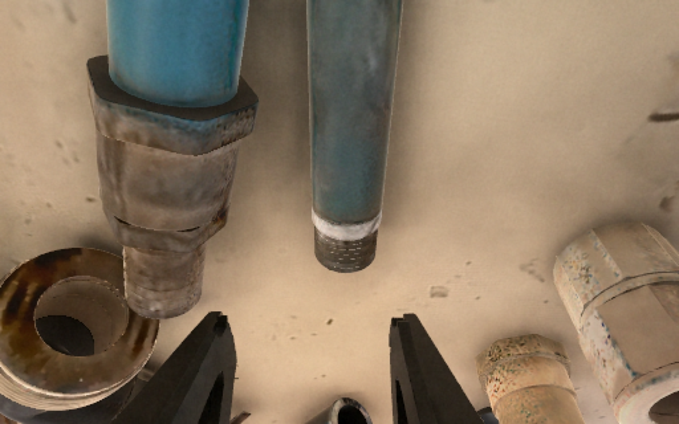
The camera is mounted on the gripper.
### What's the 3D distance the cream pipe fitting at 525,386 to the surface at 667,143 in mm? Number only.
103

### Which is at less depth: the surface at 432,244 or the short threaded pipe at 357,163?
short threaded pipe at 357,163

### Which would the camera see as farther away: the cream pipe fitting at 525,386 or the beige pipe fitting at 609,260?
cream pipe fitting

### Is the surface at 421,212 more remote from the camera than the surface at 43,8? Answer yes or no.
Yes

### When you look at this photo, can you tell me which of the two, the surface at 238,145 or the surface at 303,126, is positioned farther away from the camera that took it?
surface at 303,126

### Camera-to-surface at 463,96 range in mm? Number only.
119

